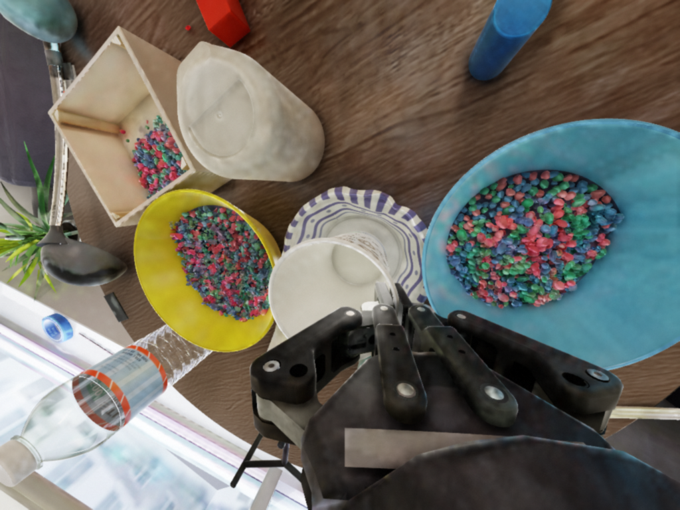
**For this image, determine the depth of the potted plant at pixel x=26, y=236. I need it in mm. Don't use digits.**
Eight hundred fifteen millimetres.

**How far is the blue block at pixel x=503, y=20 from the water bottle at pixel x=167, y=358 (mm)? Don't use digits.**
Three hundred ninety millimetres.

**Check whether the spot at pixel x=176, y=195 lies at a greater depth than the ladle at pixel x=72, y=262. Yes or no?**
No.

**The water bottle at pixel x=167, y=358 — depth (mm)? Don't use digits.**
Two hundred fifty-one millimetres.

**The cream pitcher at pixel x=232, y=92 — depth (mm)? Don't use digits.**
One hundred fifty millimetres.

